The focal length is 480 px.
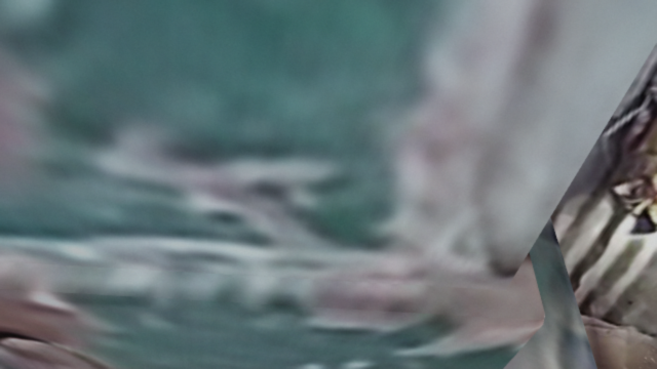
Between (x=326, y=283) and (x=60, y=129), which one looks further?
(x=326, y=283)

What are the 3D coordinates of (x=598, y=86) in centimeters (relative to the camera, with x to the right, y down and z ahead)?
(2.5, -0.9, 4.4)

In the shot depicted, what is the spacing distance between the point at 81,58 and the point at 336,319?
5.1 centimetres

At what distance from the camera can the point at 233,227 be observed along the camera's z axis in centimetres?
6.5

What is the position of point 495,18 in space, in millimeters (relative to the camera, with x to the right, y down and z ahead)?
(14, -14, 39)

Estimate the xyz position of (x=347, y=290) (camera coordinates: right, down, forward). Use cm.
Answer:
(0.3, 1.7, 7.4)

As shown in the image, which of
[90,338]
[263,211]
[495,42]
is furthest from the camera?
[90,338]

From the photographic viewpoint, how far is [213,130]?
0.051 m

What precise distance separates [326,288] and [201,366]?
38mm

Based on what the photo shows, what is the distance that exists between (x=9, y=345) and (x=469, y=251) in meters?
0.087

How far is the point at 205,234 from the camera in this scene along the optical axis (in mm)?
67

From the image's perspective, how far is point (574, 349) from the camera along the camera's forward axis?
11.5 centimetres

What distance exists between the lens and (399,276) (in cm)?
7.3

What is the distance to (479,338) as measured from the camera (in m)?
0.077

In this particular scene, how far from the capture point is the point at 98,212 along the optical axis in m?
0.064

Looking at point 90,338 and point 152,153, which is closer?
point 152,153

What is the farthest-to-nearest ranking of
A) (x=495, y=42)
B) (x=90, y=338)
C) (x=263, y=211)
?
(x=90, y=338), (x=263, y=211), (x=495, y=42)

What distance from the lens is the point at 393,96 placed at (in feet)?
0.152

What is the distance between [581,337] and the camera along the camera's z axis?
4.61 inches

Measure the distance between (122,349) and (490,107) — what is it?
3.11 inches

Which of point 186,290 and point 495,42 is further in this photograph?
point 186,290

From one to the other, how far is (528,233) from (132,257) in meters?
0.057

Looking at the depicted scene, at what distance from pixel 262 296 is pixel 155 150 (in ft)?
0.099
